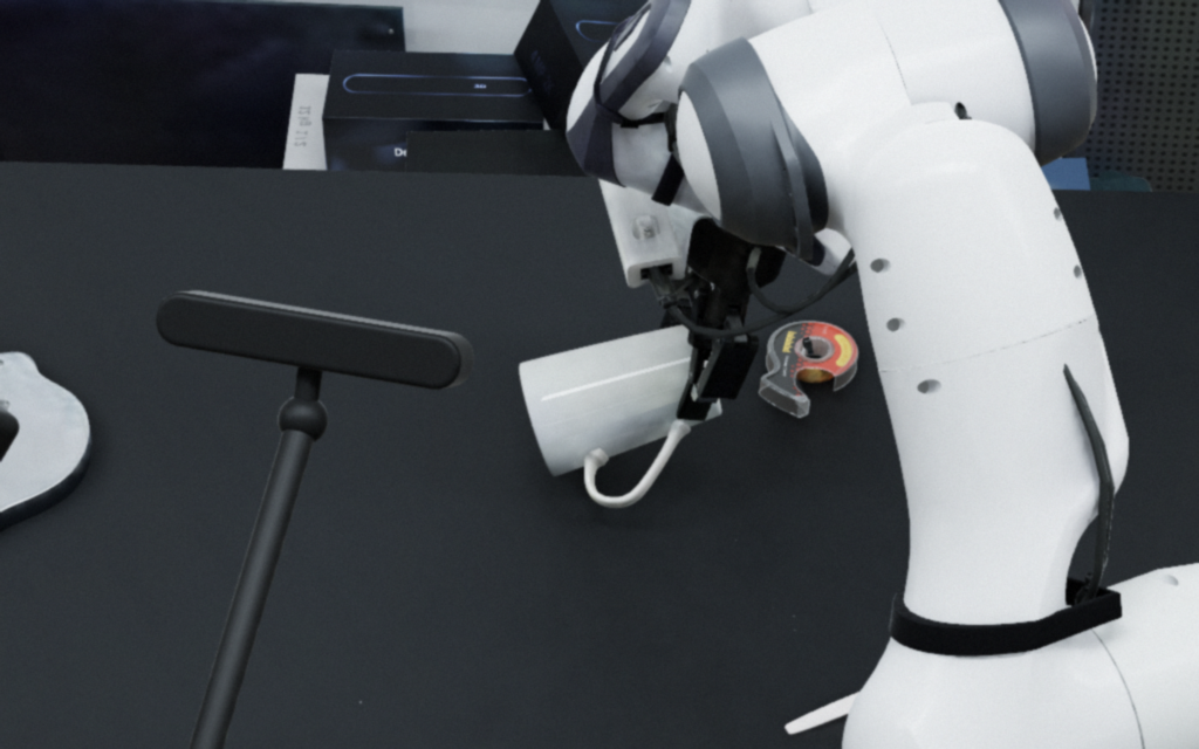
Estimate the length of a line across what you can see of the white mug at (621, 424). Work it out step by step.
True size ≈ 11.4 cm
Endpoints: (601, 342), (640, 498)
Apparent size = √((640 - 601)² + (498 - 342)²) = 161 px
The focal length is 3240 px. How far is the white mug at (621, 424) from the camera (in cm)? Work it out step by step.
Depth = focal length × true size / apparent size = 3240 × 11.4 / 161 = 229.4 cm
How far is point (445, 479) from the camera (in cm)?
234.5
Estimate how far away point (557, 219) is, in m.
2.56
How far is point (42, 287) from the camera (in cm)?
250.8
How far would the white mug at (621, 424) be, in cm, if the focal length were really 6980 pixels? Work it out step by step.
Depth = focal length × true size / apparent size = 6980 × 11.4 / 161 = 494.2 cm
